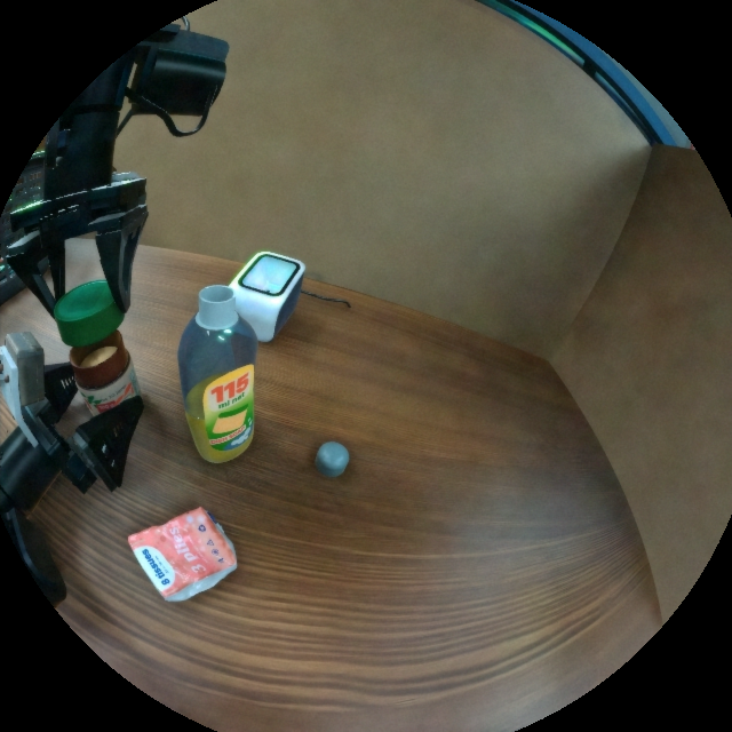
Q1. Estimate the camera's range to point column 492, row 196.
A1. 0.442 meters

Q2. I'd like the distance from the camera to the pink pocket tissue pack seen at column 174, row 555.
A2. 0.124 meters

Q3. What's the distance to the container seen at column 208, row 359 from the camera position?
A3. 0.140 meters

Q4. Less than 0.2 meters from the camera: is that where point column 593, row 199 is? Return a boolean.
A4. false

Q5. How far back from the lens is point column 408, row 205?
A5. 0.471 meters

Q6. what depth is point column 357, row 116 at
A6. 0.353 meters

